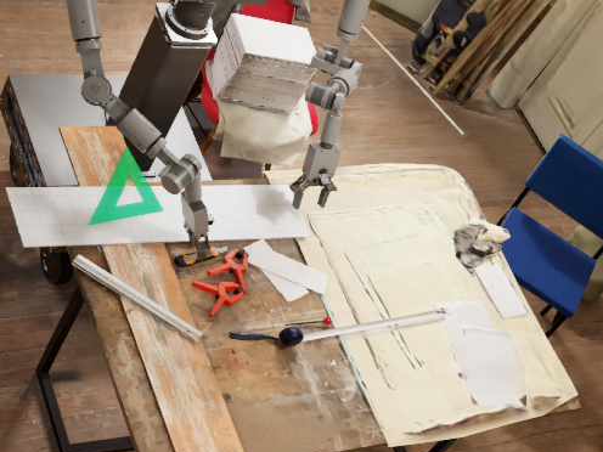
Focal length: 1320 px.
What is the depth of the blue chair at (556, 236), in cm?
497.2
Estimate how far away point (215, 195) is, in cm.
390.5
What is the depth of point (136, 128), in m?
3.374
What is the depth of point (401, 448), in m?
4.549
